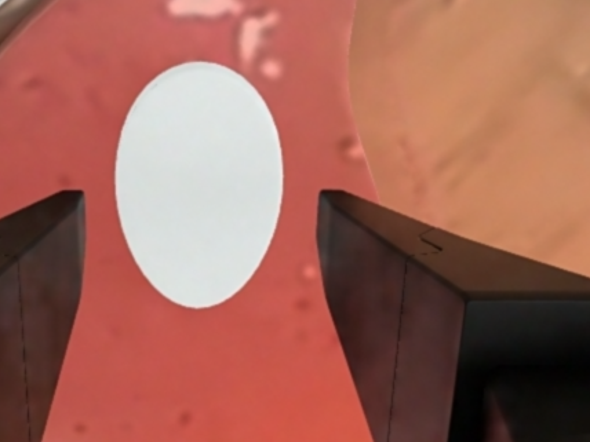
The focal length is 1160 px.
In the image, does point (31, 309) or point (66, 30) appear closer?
point (31, 309)

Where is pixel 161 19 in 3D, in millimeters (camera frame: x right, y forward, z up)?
(-23, 202, 36)

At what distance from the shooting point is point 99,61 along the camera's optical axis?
205 millimetres

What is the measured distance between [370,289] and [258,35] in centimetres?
5.6

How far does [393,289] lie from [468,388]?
0.077 feet

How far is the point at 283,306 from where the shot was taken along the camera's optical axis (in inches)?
9.22

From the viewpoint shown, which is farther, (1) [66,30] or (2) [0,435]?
(1) [66,30]

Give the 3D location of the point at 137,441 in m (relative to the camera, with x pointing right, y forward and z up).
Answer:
(-0.034, 0.250, -0.047)

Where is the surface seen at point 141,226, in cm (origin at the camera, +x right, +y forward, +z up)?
(-2.9, 21.8, -0.1)

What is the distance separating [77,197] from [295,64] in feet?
0.152

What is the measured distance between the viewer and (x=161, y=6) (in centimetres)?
20.0

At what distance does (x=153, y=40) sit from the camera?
0.204 metres

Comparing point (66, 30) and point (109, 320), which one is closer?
point (66, 30)

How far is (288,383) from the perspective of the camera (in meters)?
0.244

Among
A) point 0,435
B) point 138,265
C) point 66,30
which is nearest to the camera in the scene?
point 0,435

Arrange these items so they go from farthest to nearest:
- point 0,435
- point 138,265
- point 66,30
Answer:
point 138,265 > point 66,30 > point 0,435

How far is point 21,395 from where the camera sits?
158 millimetres

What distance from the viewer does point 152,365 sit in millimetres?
240

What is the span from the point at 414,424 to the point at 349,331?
30 mm

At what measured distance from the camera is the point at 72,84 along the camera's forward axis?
0.207 meters

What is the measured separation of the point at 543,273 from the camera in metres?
0.147

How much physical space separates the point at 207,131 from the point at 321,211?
0.085ft

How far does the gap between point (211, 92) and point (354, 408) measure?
0.079 meters
